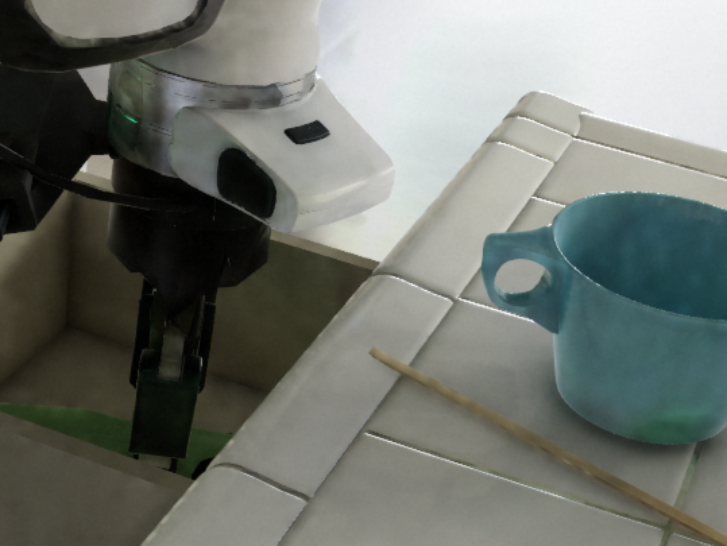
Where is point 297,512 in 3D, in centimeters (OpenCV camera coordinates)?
(-2.2, 7.9, 55.1)

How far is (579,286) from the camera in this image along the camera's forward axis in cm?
59.0

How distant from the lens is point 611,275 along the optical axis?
2.165ft

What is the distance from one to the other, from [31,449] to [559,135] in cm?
31.3

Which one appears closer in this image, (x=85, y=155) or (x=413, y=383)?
(x=413, y=383)

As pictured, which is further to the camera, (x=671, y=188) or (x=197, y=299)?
(x=671, y=188)

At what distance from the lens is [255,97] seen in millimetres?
682

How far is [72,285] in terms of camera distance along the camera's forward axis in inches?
37.75

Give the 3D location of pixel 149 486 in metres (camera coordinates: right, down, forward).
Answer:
(-0.090, 0.090, 0.697)

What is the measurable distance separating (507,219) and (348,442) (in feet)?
0.665

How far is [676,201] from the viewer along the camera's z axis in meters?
0.655

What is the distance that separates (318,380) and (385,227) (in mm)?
2122

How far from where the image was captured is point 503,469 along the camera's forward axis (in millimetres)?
590

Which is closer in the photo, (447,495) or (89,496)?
(447,495)

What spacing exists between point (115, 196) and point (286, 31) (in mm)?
98

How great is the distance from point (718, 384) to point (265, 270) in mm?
361

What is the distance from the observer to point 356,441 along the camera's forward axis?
59.3cm

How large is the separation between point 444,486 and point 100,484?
0.192 m

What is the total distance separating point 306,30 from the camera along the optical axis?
0.689 m

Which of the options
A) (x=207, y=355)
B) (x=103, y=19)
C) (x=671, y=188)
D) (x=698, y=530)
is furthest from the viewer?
(x=671, y=188)

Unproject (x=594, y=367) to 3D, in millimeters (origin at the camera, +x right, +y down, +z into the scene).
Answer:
(83, 34, 604)

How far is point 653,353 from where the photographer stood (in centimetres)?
58.5

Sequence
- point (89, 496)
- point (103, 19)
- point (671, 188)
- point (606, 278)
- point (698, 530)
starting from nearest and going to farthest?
point (698, 530)
point (103, 19)
point (606, 278)
point (89, 496)
point (671, 188)
